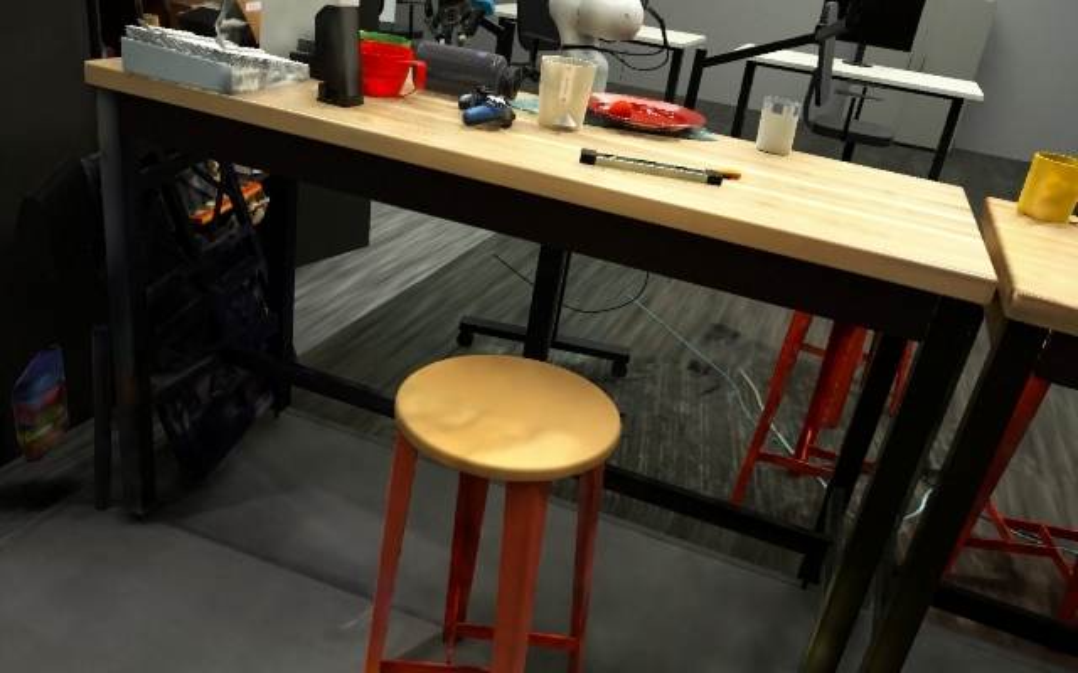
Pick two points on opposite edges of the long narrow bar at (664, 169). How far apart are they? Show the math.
Actual size: about 22.4 cm
Edge pixels: (581, 155), (722, 179)
Size in the image = sqrt((722 - 581)^2 + (179 - 155)^2) = 143 px
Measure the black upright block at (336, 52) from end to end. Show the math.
Actual size: about 16.2 cm
Edge pixels: (334, 5), (339, 107)
Size in the image = sqrt((339 - 334)^2 + (107 - 5)^2) = 102 px
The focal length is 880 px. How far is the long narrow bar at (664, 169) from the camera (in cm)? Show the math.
Depth = focal length * actual size / size in the image = 880 * 22.4 / 143 = 137.8 cm
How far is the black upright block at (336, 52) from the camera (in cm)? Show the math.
Depth = focal length * actual size / size in the image = 880 * 16.2 / 102 = 139.8 cm
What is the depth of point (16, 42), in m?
1.706
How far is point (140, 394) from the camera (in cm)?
181.5
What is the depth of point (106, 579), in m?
1.790
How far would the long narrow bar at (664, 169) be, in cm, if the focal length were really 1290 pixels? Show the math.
Depth = focal length * actual size / size in the image = 1290 * 22.4 / 143 = 202.1 cm
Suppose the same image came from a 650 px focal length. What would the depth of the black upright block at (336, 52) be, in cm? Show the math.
Depth = focal length * actual size / size in the image = 650 * 16.2 / 102 = 103.2 cm
